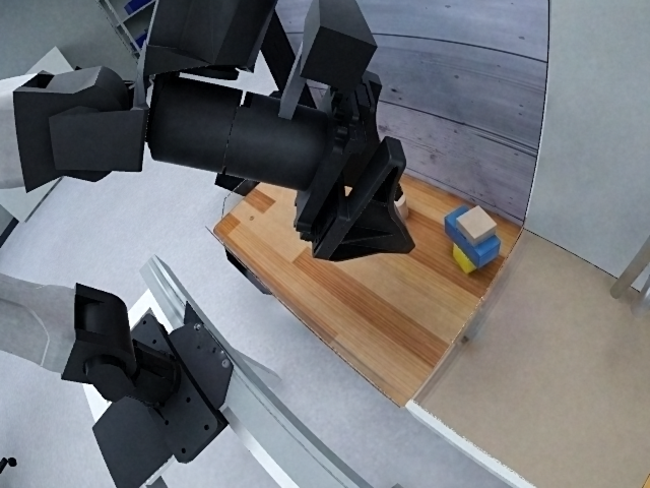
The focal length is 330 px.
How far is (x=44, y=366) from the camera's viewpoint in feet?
0.644

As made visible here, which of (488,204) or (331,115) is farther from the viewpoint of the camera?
(488,204)

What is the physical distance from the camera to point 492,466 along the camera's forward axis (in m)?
0.221

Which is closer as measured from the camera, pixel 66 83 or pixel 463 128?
pixel 66 83

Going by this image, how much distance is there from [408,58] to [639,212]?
261mm

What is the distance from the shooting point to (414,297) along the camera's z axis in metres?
0.342

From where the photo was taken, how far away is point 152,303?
1.641 ft

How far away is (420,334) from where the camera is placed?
317mm

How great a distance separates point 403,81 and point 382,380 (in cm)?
30.4

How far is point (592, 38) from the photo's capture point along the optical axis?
14.0 cm

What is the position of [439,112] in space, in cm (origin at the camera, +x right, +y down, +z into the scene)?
(11.8, -13.6, 31.1)

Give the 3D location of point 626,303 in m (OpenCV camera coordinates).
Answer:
(0.320, 0.063, 0.246)

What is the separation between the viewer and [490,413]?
0.821 ft

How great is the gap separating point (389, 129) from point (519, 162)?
171 millimetres

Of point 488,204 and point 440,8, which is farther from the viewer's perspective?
point 488,204

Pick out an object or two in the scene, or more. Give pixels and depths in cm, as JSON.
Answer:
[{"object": "natural wood block", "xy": [484, 227], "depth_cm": 28.2}, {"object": "blue rectangular block", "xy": [485, 254], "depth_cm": 28.8}]

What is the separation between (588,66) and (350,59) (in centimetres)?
18.5

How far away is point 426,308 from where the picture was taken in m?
0.331
